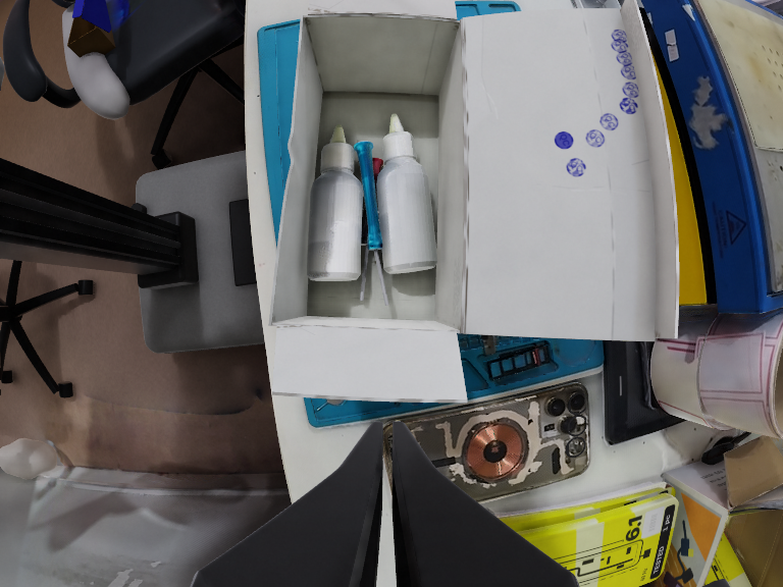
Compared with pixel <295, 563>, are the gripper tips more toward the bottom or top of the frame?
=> top
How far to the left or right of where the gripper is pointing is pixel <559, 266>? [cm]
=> 7.6 to the right
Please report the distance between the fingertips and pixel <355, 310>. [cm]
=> 17.3
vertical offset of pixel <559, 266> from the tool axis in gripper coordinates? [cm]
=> 3.0 up
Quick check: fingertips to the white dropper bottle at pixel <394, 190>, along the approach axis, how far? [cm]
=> 16.5
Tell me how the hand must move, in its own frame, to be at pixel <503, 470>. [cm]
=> 8.5 to the right; 14.4 down; 12.4 forward
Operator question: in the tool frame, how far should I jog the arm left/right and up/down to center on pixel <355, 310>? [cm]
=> 2.4 to the left; 3.1 down
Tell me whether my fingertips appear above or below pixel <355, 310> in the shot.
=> below
